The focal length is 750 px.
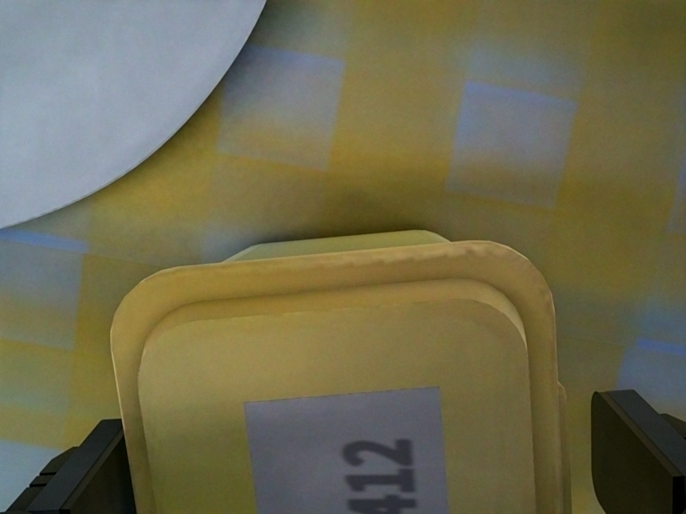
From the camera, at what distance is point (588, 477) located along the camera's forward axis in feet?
0.640

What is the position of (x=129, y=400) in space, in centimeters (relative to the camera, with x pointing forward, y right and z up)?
(12.3, -3.5, -2.3)

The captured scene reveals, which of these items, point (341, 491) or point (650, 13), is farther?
point (650, 13)

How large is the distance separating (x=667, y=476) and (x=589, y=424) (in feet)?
0.287

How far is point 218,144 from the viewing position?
18.1 cm

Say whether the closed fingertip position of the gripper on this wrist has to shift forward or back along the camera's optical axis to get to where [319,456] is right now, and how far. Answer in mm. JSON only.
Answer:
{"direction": "back", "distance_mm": 36}

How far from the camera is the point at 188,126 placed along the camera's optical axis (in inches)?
7.11

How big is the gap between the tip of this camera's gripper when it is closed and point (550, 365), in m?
0.046

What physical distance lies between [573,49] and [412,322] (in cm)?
9.7

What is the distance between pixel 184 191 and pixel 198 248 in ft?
0.047

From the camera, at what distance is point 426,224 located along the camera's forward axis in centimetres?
18.4

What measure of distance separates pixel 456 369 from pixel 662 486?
0.034 meters

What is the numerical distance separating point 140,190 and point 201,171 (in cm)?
1.6

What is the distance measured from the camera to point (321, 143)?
0.593ft

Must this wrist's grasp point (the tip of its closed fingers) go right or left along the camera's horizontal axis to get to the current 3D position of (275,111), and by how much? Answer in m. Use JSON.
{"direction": "left", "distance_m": 0.021}

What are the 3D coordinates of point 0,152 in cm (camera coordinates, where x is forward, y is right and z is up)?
(17.0, -7.7, 2.3)

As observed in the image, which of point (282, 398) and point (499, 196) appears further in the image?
point (499, 196)

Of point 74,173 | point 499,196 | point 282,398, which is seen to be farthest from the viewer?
point 499,196

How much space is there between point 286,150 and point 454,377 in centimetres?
8.7

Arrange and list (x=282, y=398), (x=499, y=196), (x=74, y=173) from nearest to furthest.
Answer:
1. (x=282, y=398)
2. (x=74, y=173)
3. (x=499, y=196)

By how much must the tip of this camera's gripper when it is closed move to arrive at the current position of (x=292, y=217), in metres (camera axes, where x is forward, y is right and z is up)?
(0.033, -0.017, 0.046)

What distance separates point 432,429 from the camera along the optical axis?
11.3 cm

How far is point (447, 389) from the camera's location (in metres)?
0.112

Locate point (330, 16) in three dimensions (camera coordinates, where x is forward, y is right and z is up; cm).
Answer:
(17.5, -0.3, 5.6)

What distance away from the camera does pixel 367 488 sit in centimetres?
11.5

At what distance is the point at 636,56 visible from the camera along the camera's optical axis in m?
0.175
